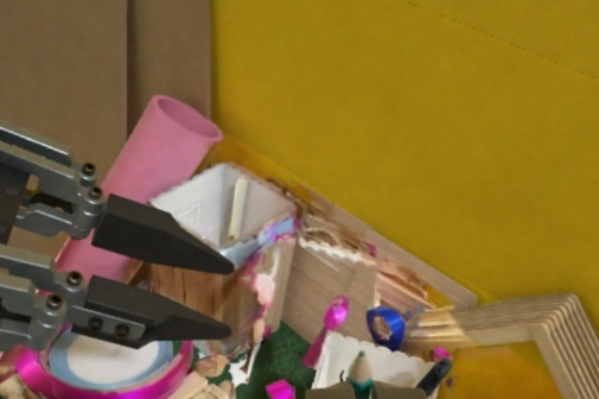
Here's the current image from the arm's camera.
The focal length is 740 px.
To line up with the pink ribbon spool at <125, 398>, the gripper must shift left.
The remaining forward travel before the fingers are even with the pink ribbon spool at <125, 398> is 0.242 m.
